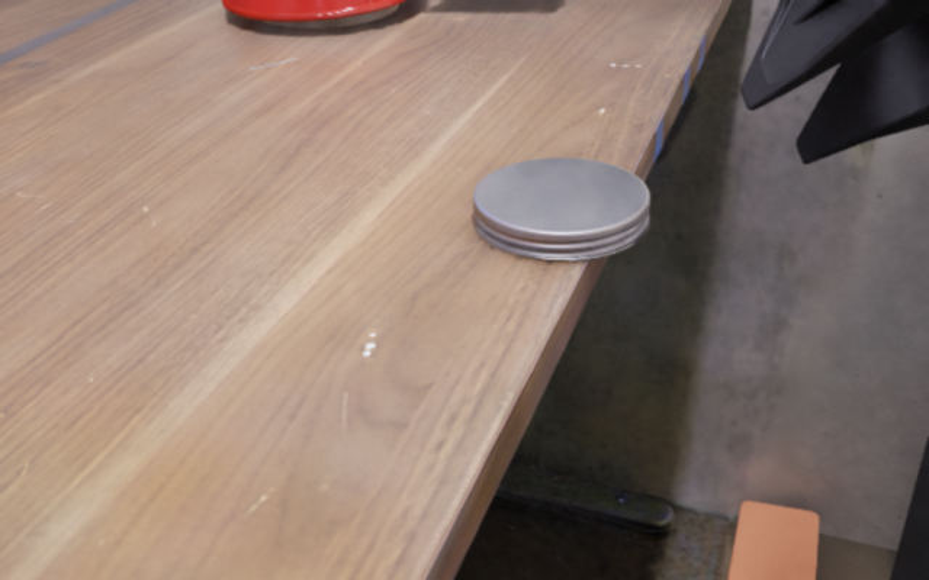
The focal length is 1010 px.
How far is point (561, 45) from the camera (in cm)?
72.2
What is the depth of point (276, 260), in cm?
46.3
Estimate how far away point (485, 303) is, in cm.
42.6
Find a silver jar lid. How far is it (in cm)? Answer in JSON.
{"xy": [565, 215], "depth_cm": 46.0}
